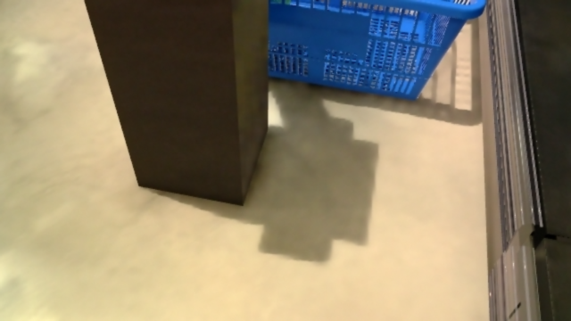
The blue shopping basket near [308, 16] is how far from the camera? In camera coordinates, the blue shopping basket near [308, 16] has a depth of 72.7 centimetres.
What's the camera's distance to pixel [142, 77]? Looking through the camera, pixel [142, 77] is about 55.1 centimetres away.
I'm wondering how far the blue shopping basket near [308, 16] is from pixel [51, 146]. As the crow flies, pixel [51, 146] to the blue shopping basket near [308, 16] is 39.5 centimetres.
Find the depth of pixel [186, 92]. Measured from the camera, pixel [186, 92] is 55.3 centimetres away.
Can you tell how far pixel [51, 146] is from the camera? The camera sees pixel [51, 146] at a depth of 74.5 centimetres.
